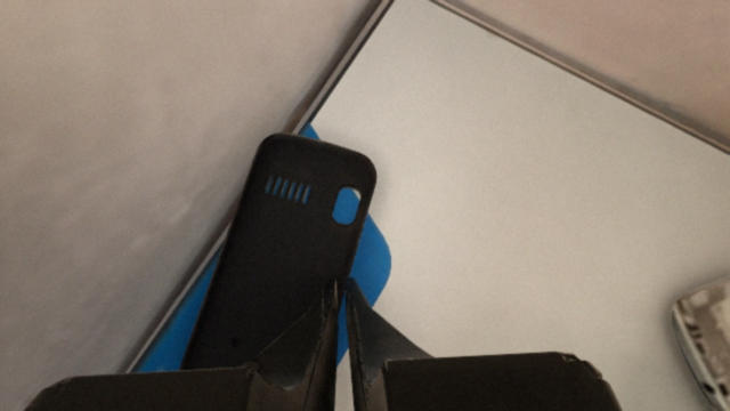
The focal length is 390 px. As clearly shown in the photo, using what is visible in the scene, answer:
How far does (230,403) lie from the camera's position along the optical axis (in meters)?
0.033

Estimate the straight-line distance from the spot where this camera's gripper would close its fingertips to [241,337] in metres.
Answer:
0.049

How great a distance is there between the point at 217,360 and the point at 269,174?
78mm

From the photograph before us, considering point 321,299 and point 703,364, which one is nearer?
point 321,299

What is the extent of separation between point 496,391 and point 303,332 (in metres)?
0.068

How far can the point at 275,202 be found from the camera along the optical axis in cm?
16.5

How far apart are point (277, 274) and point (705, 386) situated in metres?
0.171

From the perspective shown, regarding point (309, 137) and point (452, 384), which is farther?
point (309, 137)

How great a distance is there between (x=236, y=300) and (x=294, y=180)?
0.180ft

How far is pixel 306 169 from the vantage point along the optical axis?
168 millimetres

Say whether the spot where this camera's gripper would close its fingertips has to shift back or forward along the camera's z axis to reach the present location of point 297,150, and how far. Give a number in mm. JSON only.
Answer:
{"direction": "forward", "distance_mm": 27}

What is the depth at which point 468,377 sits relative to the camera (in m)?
0.034

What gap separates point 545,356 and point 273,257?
137 mm

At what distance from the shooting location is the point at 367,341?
0.282 feet

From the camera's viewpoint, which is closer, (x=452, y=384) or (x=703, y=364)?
(x=452, y=384)

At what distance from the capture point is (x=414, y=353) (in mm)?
78

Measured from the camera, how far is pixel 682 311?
15.1cm

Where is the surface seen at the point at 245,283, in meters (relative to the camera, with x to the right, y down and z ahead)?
(-0.049, 0.032, 0.158)

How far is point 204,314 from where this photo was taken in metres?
0.153

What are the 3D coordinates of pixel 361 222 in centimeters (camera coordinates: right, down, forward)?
(-0.2, 0.7, 16.3)

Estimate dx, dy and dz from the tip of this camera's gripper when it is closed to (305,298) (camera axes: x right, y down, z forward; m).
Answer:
(-0.015, 0.012, 0.014)

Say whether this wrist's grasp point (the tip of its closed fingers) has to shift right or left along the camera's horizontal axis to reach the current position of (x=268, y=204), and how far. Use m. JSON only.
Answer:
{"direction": "left", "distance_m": 0.032}

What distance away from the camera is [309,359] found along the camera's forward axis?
7.8cm

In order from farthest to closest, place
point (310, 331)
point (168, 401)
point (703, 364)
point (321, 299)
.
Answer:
1. point (703, 364)
2. point (321, 299)
3. point (310, 331)
4. point (168, 401)

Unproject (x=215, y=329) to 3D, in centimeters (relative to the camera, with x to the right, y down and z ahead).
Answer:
(-6.0, 4.9, 15.4)

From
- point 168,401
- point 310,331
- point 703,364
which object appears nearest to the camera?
point 168,401

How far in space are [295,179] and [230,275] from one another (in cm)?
4.8
